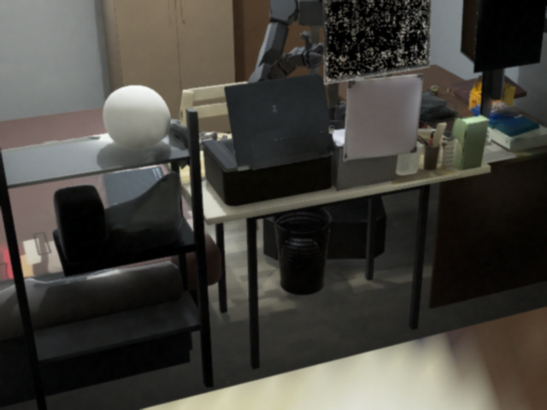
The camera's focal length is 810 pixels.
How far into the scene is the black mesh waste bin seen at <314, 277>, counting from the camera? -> roughly 378 cm
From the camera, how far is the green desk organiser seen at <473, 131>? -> roughly 318 cm
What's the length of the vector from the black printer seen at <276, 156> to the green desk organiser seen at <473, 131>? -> roughly 81 cm
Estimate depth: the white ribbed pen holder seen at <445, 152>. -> roughly 323 cm
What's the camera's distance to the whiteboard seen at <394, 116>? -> roughly 301 cm
